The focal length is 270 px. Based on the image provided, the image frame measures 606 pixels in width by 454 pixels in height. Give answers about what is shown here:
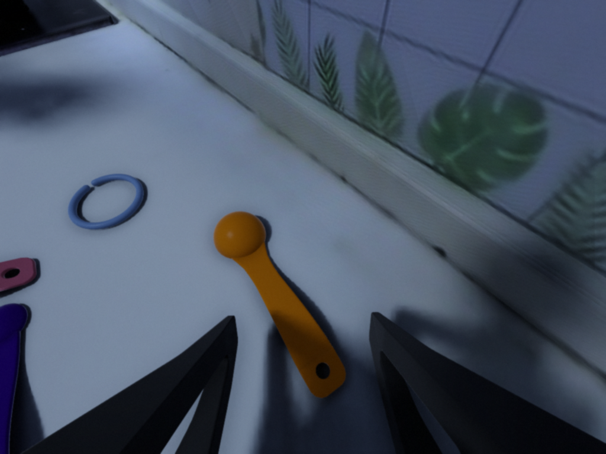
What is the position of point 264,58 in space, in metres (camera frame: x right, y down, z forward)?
(-0.029, -0.128, 0.207)

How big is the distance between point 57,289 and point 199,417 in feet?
0.39

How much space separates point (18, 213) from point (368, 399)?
234 mm

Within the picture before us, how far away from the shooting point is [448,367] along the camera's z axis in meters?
0.07

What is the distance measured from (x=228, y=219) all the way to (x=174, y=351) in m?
0.07

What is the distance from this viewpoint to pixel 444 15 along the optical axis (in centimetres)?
10.5

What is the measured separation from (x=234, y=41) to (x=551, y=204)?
0.24 meters

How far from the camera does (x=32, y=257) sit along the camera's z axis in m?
0.16

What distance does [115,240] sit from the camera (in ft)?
0.53

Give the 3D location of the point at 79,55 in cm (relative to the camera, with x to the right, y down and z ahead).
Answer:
(-23.5, -18.1, 28.6)

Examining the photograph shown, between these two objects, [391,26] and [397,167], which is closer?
[391,26]

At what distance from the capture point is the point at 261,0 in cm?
17.4

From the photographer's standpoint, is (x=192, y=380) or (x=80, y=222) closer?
(x=192, y=380)

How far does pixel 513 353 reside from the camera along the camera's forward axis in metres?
0.13

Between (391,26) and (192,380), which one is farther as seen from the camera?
(391,26)

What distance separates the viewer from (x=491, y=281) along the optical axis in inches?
5.55

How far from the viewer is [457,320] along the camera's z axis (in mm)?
138
